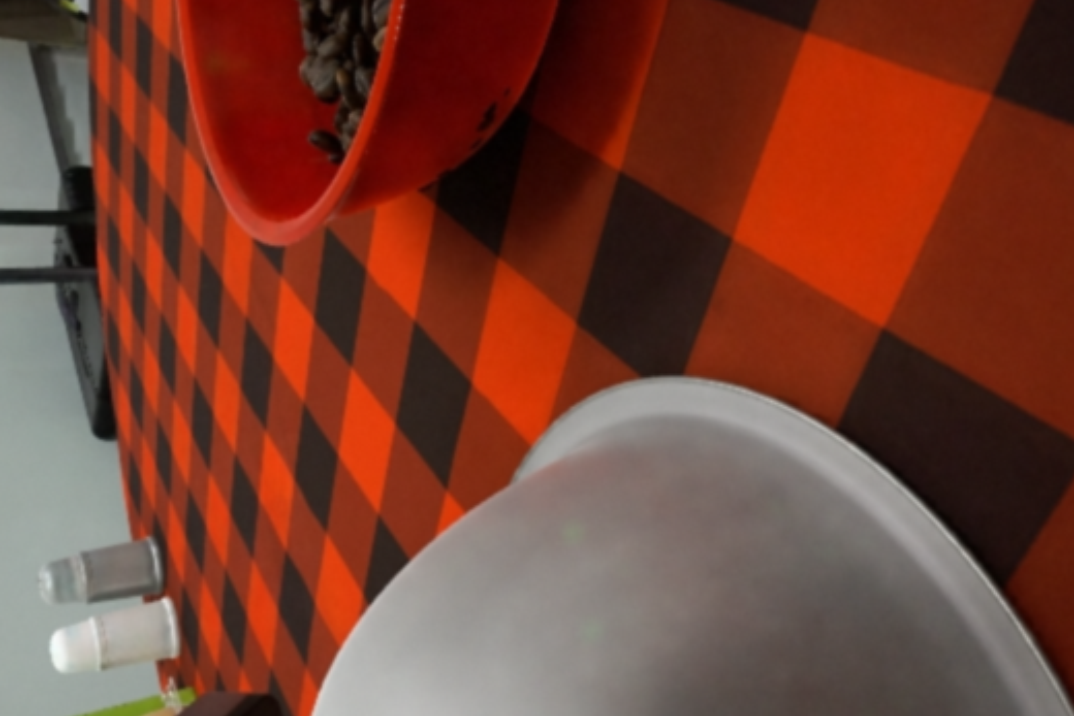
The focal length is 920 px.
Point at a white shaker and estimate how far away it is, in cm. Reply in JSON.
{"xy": [135, 636], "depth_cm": 61.4}
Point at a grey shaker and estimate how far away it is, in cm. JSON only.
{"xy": [67, 587], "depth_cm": 62.0}
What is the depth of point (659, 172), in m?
0.20
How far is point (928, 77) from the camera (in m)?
0.15
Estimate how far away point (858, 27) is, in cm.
15.6
